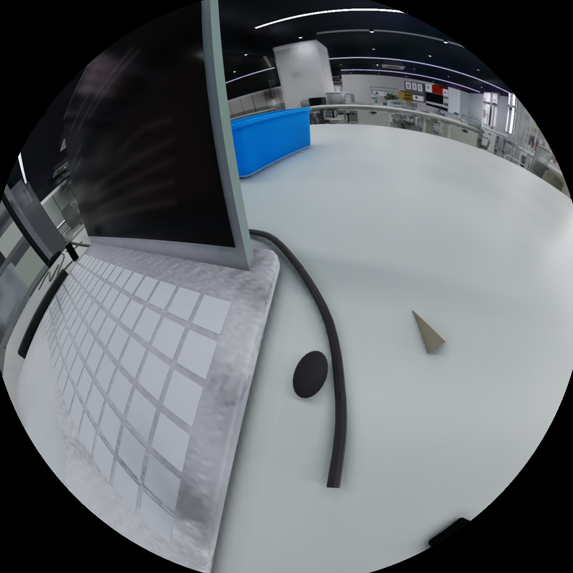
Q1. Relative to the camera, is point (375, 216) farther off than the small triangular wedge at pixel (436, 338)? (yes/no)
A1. Yes

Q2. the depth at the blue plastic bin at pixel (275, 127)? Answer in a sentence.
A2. Judging by eye, the blue plastic bin at pixel (275, 127) is 242 millimetres from the camera.

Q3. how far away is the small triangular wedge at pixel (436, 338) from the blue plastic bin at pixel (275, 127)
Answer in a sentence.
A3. Going straight from the blue plastic bin at pixel (275, 127) to the small triangular wedge at pixel (436, 338) covers 319 millimetres.

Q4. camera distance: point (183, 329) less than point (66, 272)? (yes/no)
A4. Yes

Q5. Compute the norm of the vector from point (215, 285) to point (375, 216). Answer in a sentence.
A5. Point (375, 216) lies at a distance from point (215, 285) of about 134 millimetres.

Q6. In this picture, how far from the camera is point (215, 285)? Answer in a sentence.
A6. The camera is separated from point (215, 285) by 113 millimetres.

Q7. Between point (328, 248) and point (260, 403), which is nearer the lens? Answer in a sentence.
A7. Checking point (260, 403) against point (328, 248), the one with less depth is point (260, 403).

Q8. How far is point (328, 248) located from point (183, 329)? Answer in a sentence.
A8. Point (328, 248) and point (183, 329) are 103 millimetres apart.

